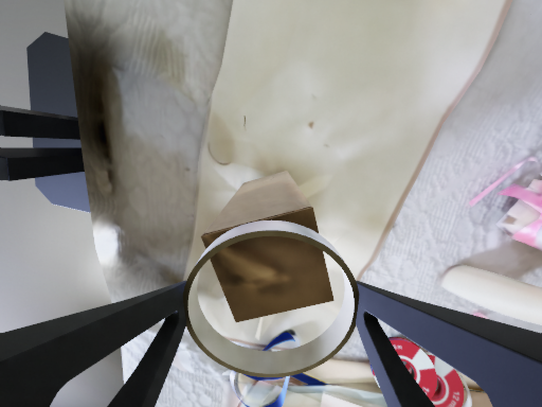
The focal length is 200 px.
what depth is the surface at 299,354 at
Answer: 10.6 cm
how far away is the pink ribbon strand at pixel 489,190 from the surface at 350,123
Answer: 22.0 cm
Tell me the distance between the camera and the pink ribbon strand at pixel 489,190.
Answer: 27.5 cm
